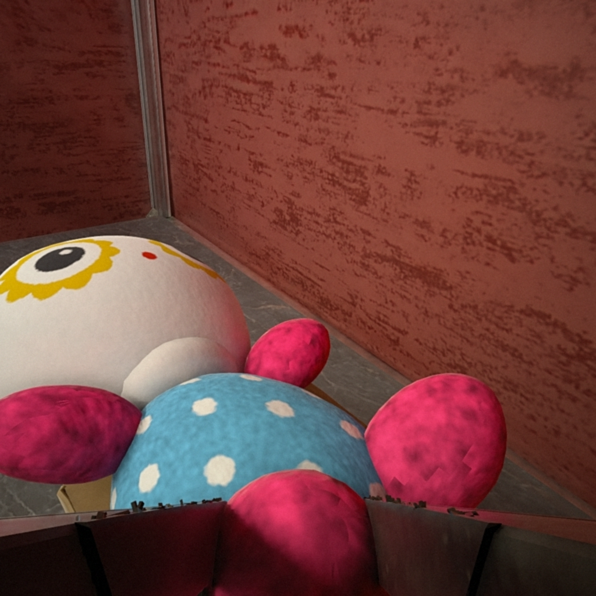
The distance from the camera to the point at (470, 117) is 0.396 meters.
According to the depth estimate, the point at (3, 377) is 0.142 meters from the camera.
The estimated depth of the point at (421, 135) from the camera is 0.440 meters.
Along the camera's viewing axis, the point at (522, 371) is 0.426 meters out.
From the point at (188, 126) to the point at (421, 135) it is 0.534 meters.
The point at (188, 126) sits 0.841 meters from the camera.
